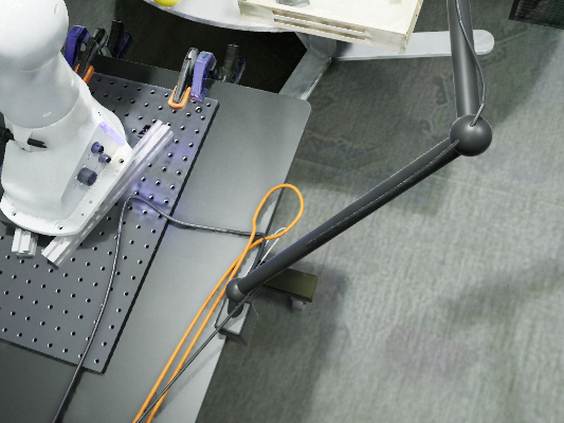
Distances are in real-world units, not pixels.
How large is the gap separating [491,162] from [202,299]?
1.150 meters

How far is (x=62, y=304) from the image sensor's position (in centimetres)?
102.1

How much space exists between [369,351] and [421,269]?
0.835 feet

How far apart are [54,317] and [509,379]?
1106mm

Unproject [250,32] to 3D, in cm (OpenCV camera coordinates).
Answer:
(-9.9, -56.0, 217.7)

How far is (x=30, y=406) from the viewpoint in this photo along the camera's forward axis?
0.977 m

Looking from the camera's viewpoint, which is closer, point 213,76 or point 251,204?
point 251,204

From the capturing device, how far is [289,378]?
1.712 meters

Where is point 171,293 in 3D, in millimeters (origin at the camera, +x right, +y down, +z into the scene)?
(-161, 120, 1019)

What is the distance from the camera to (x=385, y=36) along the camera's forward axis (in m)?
1.155

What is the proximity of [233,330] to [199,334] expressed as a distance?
0.060 meters

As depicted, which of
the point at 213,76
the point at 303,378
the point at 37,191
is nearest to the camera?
the point at 37,191

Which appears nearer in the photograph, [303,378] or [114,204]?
[114,204]

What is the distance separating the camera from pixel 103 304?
3.304ft

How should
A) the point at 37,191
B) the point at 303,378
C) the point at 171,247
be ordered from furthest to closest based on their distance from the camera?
1. the point at 303,378
2. the point at 171,247
3. the point at 37,191

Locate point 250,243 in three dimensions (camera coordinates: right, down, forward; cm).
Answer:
(-4.6, 4.7, 101.8)

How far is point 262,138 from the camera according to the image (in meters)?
1.108

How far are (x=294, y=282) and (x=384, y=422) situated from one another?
15.39 inches

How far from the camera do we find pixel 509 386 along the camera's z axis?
5.392 ft

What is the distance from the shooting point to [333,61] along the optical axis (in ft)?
6.870

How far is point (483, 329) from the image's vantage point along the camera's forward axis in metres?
1.707

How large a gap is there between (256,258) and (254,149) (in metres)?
0.195

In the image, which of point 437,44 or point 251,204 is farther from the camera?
point 437,44
